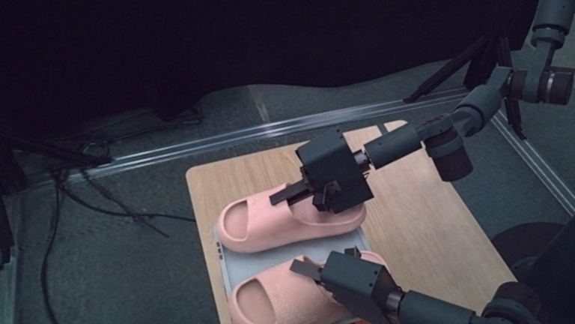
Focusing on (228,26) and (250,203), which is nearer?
(250,203)

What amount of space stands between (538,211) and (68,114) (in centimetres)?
193.3

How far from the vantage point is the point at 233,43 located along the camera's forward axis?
219.2 centimetres

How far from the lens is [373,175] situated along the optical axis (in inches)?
47.18

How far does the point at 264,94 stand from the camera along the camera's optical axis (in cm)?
234.4

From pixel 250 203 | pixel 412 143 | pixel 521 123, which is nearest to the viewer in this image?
pixel 412 143

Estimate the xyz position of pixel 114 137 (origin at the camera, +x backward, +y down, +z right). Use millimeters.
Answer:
(-2132, -105, -746)

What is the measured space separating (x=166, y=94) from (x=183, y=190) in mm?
447

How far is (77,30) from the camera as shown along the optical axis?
1.834 m

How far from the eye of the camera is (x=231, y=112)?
7.407 ft

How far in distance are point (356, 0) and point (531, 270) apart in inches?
49.38

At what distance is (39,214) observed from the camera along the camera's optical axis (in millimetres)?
1880

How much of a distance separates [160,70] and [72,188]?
0.591 meters

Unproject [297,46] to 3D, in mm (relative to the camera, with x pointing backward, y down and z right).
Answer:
(-2188, -510, 45)

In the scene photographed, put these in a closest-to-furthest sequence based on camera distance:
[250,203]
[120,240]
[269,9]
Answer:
[250,203] → [120,240] → [269,9]

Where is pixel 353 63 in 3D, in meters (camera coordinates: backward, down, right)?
(-2.266, -0.453, 0.305)

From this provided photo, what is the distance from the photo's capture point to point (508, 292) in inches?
24.17

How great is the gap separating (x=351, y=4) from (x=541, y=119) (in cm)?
102.2

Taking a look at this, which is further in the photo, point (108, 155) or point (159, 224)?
point (108, 155)

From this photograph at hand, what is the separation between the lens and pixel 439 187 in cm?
117.7

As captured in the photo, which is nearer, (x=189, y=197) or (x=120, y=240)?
(x=120, y=240)

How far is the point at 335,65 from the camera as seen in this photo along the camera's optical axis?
2242 mm

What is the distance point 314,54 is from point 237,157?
1106 mm
